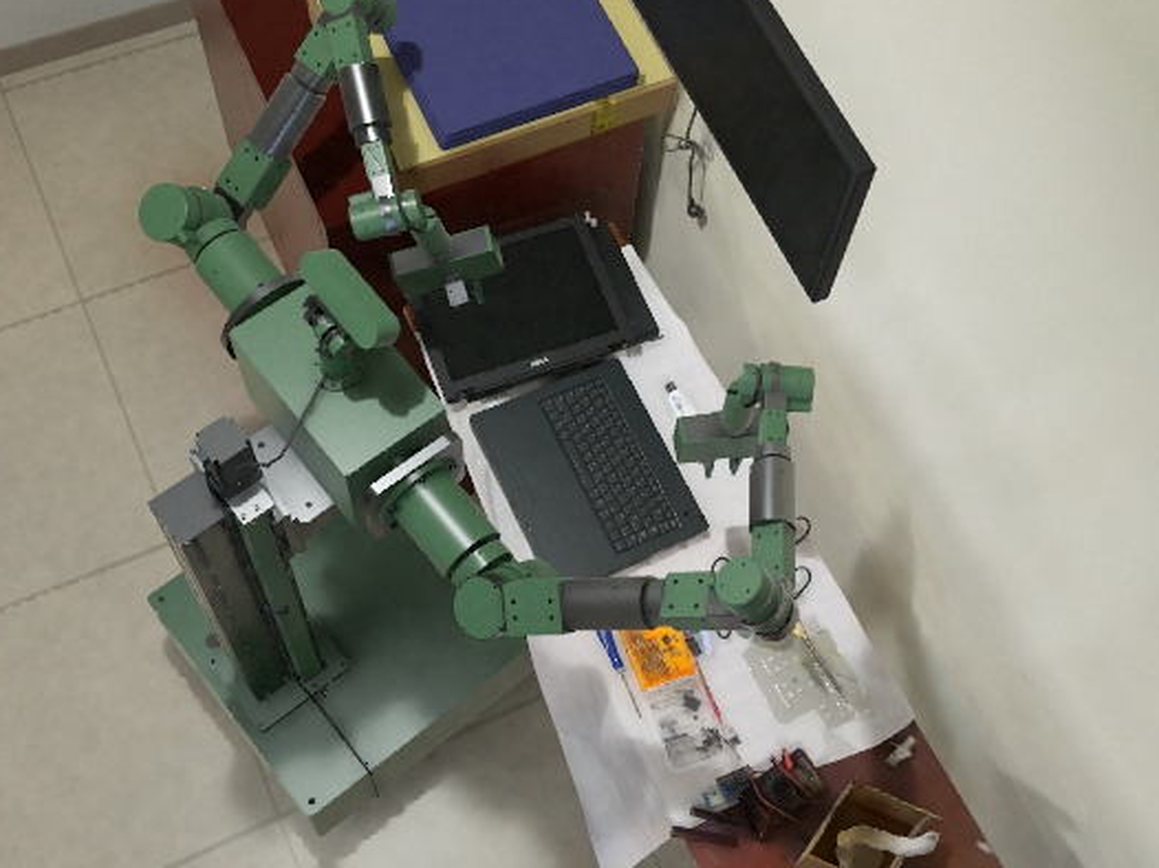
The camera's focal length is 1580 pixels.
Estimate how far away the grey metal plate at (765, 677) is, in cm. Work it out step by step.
True size: about 14.1 cm
Opposite edges: (767, 701), (845, 660)
Size in the image = sqrt((845 - 767)^2 + (701 - 660)^2) = 88 px
Depth = focal length * true size / size in the image = 1580 * 14.1 / 88 = 253.2 cm
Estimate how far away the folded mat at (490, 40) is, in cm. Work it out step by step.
True size: about 35.1 cm
Opposite edges: (401, 71), (601, 4)
Size in the image = sqrt((601 - 401)^2 + (71 - 4)^2) = 211 px
Depth = focal length * true size / size in the image = 1580 * 35.1 / 211 = 262.8 cm
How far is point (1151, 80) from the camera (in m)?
1.502
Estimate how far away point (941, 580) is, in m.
2.403
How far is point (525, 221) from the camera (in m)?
2.799
